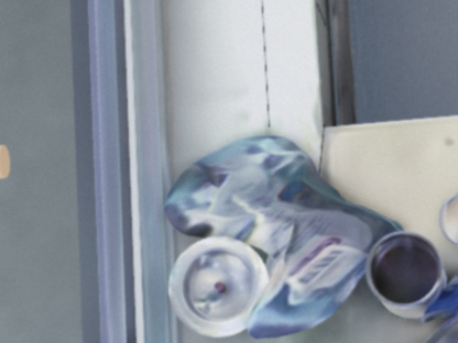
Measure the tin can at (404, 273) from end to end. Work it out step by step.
Real size ≈ 6.5 cm
Edges: (379, 299), (434, 245)
Apparent size = √((434 − 379)² + (299 − 245)²) = 77 px
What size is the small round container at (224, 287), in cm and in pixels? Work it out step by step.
Real size ≈ 8.7 cm
Edges: (194, 330), (236, 239)
Apparent size = √((236 − 194)² + (330 − 239)²) = 100 px
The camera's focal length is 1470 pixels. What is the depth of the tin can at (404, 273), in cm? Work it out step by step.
Depth = focal length × real size ÷ apparent size = 1470 × 6.5 ÷ 77 = 124.1 cm
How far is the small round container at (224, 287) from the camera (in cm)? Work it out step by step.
Depth = focal length × real size ÷ apparent size = 1470 × 8.7 ÷ 100 = 127.9 cm
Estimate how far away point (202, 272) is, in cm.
130.0
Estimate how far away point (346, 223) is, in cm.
130.7
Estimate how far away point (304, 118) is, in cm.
136.6
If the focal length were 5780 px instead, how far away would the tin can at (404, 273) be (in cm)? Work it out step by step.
Depth = focal length × real size ÷ apparent size = 5780 × 6.5 ÷ 77 = 487.9 cm
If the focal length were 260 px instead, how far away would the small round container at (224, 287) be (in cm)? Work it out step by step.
Depth = focal length × real size ÷ apparent size = 260 × 8.7 ÷ 100 = 22.6 cm
